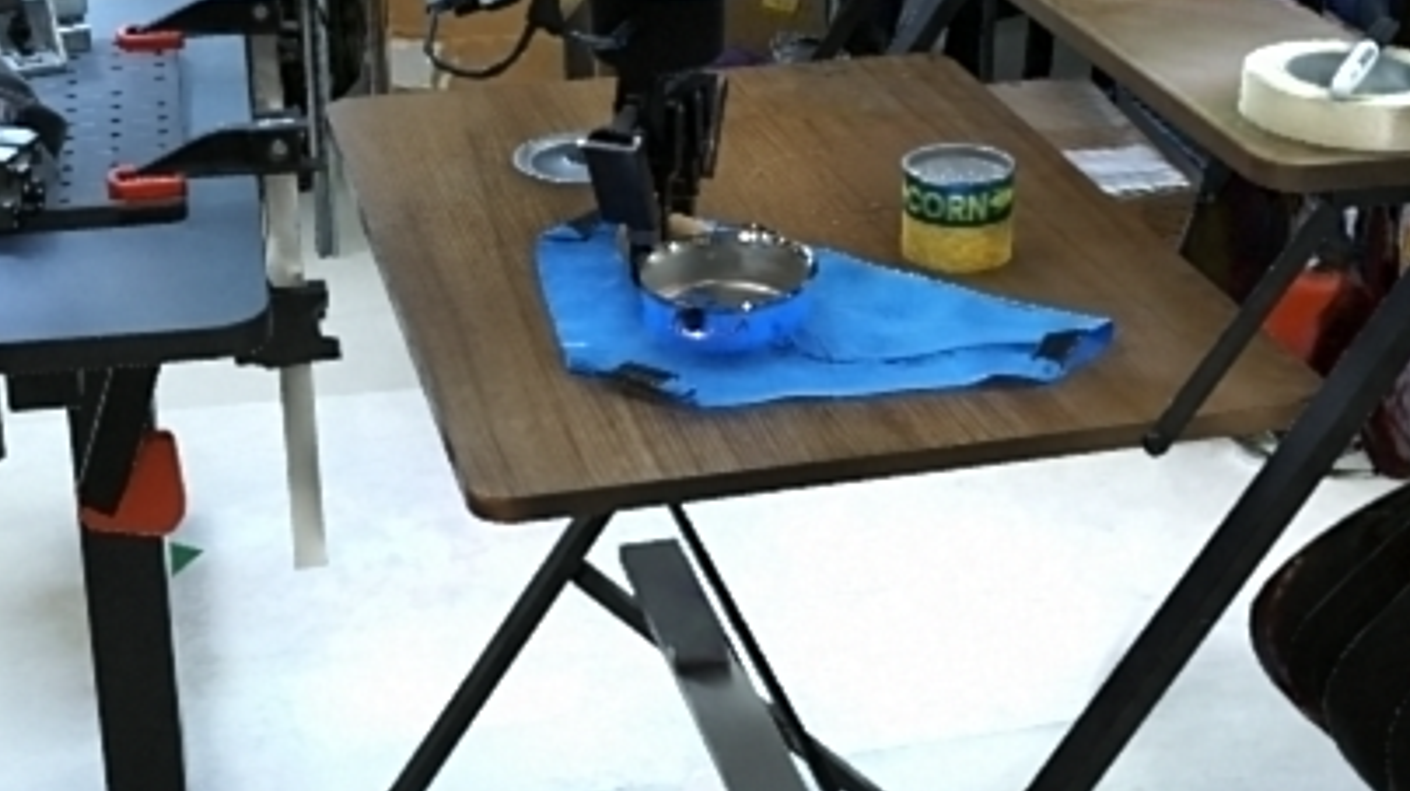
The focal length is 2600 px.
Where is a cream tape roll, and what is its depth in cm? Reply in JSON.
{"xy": [1275, 75], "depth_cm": 132.0}
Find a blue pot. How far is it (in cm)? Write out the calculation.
Pixel: (764, 281)
Edge pixels: (644, 313), (818, 263)
Apparent size = √((818 - 644)² + (313 - 263)²) = 181 px
Physical size ≈ 9.7 cm
Distance = focal length × physical size / apparent size = 2600 × 9.7 / 181 = 139.3 cm
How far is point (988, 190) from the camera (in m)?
1.463
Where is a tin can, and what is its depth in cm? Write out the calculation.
Pixel: (974, 232)
Edge pixels: (902, 219), (1010, 226)
Apparent size = √((1010 - 902)² + (226 - 219)²) = 108 px
Physical size ≈ 6.1 cm
Distance = focal length × physical size / apparent size = 2600 × 6.1 / 108 = 146.9 cm
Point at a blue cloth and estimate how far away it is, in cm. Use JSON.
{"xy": [925, 351], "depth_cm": 136.0}
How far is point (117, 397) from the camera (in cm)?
139.0
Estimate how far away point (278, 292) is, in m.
1.391
